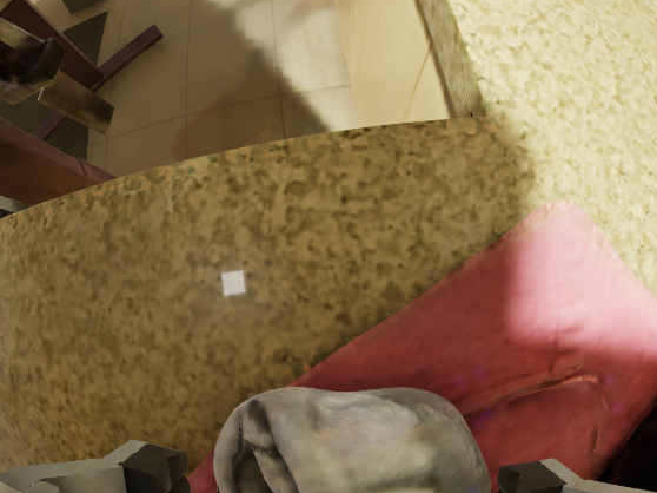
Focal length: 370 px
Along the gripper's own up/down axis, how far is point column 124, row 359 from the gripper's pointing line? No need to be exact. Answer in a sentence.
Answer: You need 0.02 metres up.
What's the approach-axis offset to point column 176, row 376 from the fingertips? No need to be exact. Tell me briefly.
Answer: 0.06 metres.
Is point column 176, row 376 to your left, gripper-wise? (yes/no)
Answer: Yes.
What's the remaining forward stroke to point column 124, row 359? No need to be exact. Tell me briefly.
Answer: 0.06 metres in the pointing direction.
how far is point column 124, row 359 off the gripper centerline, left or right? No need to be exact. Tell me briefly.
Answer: 0.09 metres to the left, more or less.
